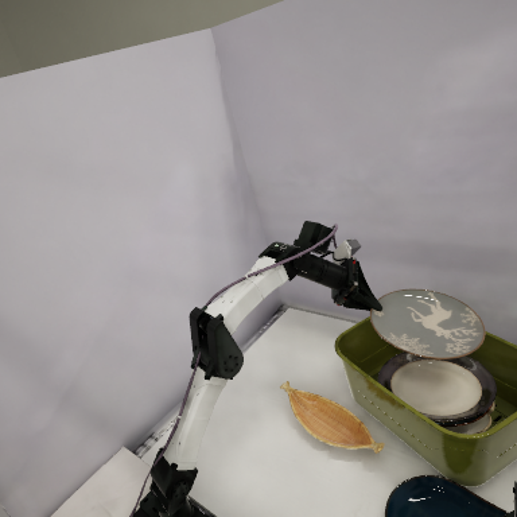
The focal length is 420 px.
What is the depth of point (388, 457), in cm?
89.9
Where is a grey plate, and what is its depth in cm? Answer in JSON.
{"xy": [423, 334], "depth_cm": 86.6}
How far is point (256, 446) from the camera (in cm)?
101.3
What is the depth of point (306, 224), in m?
0.926
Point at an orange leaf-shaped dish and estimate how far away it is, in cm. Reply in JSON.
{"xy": [339, 420], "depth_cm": 100.3}
